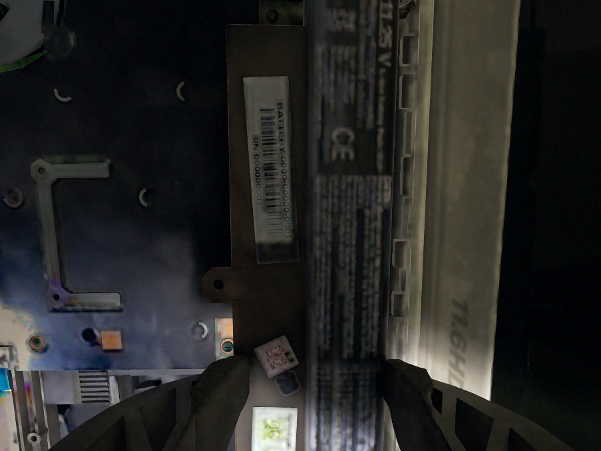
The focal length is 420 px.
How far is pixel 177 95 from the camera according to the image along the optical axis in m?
0.13

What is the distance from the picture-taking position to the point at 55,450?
0.07 meters

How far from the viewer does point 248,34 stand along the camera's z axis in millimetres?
99

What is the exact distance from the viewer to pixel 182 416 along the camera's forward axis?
0.07 metres

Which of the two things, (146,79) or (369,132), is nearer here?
(369,132)

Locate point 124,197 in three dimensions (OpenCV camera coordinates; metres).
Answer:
(-0.056, -0.009, 0.133)

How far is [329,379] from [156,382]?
0.253ft

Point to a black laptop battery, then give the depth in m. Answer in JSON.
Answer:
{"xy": [289, 318], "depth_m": 0.109}

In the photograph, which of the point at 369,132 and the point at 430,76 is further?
the point at 430,76

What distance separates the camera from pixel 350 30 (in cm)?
9.6

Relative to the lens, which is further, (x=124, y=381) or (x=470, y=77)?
(x=124, y=381)

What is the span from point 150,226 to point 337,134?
0.07 m

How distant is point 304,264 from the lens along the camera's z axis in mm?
107

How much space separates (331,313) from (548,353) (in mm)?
56

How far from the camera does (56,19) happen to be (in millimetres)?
125

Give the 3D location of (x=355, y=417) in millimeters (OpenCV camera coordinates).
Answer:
(14, 50, 110)

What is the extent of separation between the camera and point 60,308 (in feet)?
0.46

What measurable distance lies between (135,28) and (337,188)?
7.9 centimetres
